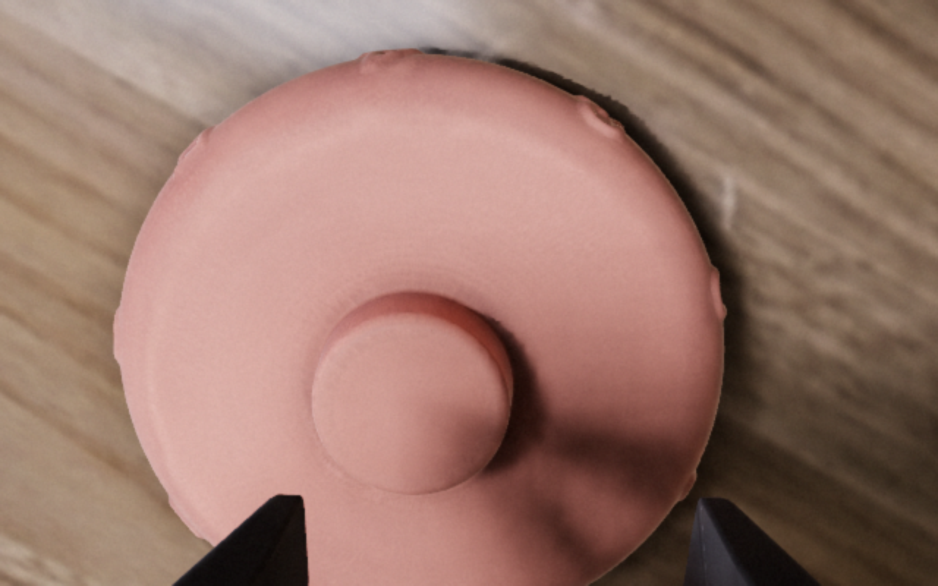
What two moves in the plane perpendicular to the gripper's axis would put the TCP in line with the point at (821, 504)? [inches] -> 2.0 inches right / 1.4 inches down.
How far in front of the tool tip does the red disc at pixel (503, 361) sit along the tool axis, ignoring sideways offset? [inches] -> 1.4 inches.
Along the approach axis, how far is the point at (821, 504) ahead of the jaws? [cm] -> 5.1 centimetres.
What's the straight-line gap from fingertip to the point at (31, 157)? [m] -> 0.094 metres.
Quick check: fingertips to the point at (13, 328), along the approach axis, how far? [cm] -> 5.6 centimetres.
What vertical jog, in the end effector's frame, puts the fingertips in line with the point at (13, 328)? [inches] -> 0.4 inches down.
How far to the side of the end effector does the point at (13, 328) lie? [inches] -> 2.9 inches left.
